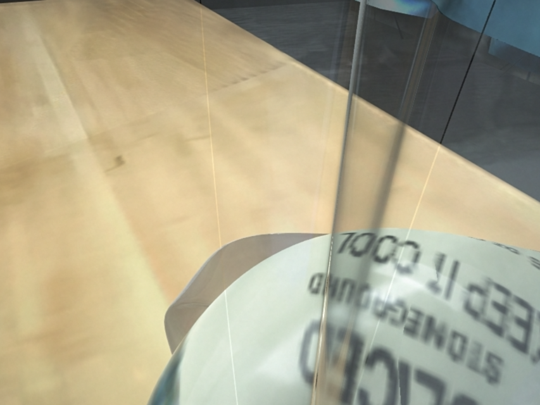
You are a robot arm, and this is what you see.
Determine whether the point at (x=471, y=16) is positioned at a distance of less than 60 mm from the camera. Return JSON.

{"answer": false}

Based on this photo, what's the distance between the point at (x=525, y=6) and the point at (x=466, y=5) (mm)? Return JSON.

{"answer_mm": 8}

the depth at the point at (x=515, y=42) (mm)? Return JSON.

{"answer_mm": 112}

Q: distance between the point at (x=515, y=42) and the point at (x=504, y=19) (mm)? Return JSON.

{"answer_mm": 4}

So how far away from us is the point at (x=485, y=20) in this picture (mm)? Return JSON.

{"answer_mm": 113}

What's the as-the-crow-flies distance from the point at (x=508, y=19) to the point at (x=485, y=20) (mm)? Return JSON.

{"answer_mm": 3}

